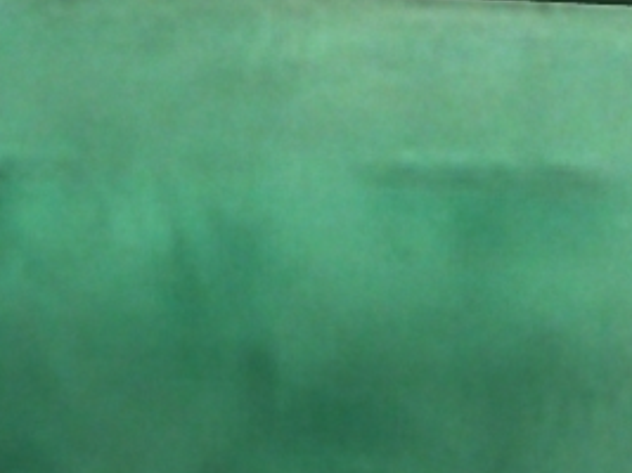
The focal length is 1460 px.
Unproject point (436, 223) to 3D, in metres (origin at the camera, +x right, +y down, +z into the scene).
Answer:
(0.017, -0.002, 0.206)

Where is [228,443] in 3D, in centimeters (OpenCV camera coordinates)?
(-1.3, 3.1, 21.7)

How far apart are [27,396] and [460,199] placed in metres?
0.070

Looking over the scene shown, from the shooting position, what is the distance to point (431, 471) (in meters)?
0.216

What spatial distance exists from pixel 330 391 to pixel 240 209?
0.030 m

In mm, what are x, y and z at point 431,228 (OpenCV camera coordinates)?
(16, -1, 206)

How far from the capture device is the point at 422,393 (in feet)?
0.699

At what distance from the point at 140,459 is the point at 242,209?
0.042 meters

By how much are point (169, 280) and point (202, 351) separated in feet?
0.038

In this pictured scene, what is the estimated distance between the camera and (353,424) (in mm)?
215

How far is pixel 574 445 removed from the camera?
0.702 feet

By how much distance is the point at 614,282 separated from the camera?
0.207m

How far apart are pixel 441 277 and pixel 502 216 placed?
1.3 centimetres

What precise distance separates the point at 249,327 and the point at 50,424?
33 mm

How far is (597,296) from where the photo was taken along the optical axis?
20.7 cm

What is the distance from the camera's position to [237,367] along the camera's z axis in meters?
0.213

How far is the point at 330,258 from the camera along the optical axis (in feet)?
0.683

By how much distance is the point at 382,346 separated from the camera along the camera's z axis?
0.693ft
